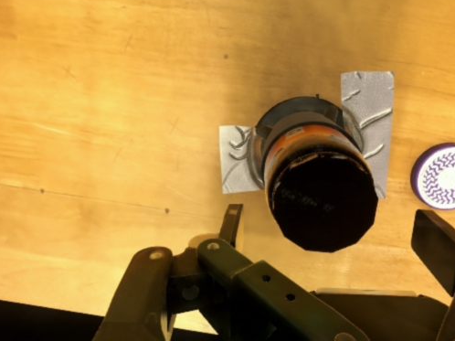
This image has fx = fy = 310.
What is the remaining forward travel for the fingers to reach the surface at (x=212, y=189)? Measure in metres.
Roughly 0.146 metres ahead of the tips.

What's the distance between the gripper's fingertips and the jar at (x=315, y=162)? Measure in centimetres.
Something like 2.9 centimetres.

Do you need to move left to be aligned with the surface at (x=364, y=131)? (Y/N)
N

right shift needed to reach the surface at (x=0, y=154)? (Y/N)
N

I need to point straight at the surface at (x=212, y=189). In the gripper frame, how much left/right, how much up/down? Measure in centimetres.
The gripper should go 8.6 centimetres to the left and 4.7 centimetres down.

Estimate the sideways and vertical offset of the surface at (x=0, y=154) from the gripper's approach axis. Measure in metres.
To center the surface at (x=0, y=154) on the tool axis, the gripper moves 0.307 metres to the left and 0.013 metres down.

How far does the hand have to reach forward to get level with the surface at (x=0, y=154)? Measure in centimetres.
Roughly 15.3 centimetres ahead of the tips.

